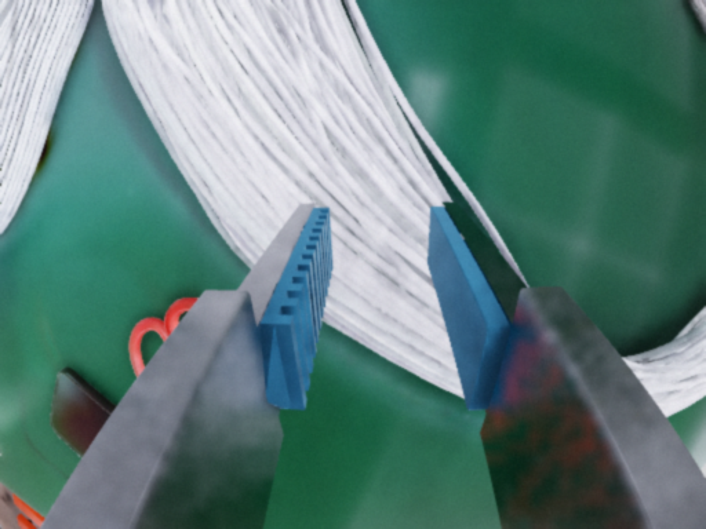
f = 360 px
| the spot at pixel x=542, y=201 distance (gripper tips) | 11.8 centimeters |
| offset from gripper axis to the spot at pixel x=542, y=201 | 8.5 centimeters to the right, then 1.2 centimeters down |
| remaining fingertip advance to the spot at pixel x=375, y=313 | 4.1 centimeters |
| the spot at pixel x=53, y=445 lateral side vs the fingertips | left |
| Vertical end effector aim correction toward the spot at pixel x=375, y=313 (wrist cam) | down |
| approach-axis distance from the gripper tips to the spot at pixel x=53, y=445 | 2.2 centimeters |
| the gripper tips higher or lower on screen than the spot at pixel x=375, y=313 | higher |
